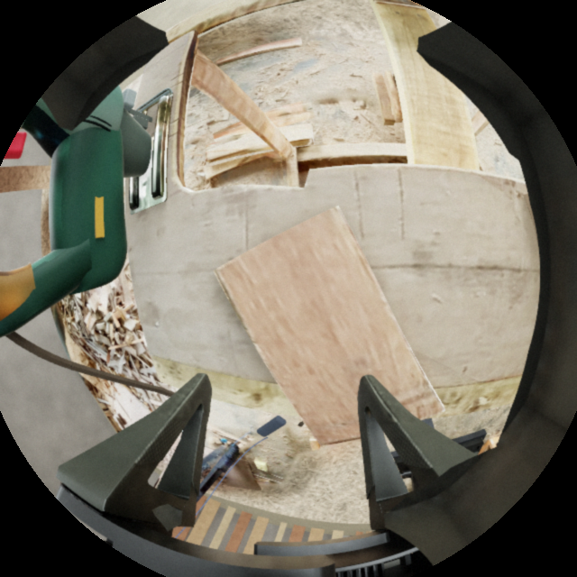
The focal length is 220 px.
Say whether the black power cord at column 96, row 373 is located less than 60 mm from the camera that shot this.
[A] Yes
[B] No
[B]
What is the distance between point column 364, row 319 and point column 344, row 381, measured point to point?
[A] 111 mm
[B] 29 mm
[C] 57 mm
[C]
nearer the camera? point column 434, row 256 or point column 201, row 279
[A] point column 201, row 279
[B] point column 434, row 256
[B]
